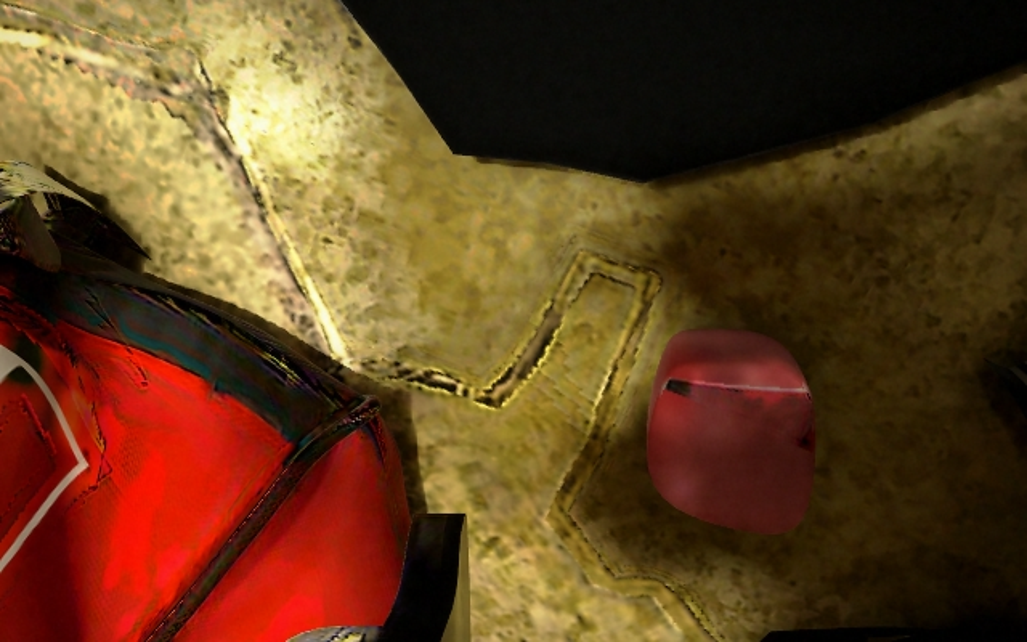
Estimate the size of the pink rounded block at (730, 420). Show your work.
True size ≈ 5.5 cm
Edges: (730, 329), (730, 528)
Apparent size = 528 - 329 = 199 px
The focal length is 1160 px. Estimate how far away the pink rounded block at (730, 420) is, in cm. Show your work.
Depth = focal length × true size / apparent size = 1160 × 5.5 / 199 = 32.1 cm
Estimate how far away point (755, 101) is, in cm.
28.7
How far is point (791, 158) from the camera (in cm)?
32.8
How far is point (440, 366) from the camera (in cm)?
35.7
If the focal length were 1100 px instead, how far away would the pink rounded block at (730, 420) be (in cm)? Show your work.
Depth = focal length × true size / apparent size = 1100 × 5.5 / 199 = 30.4 cm
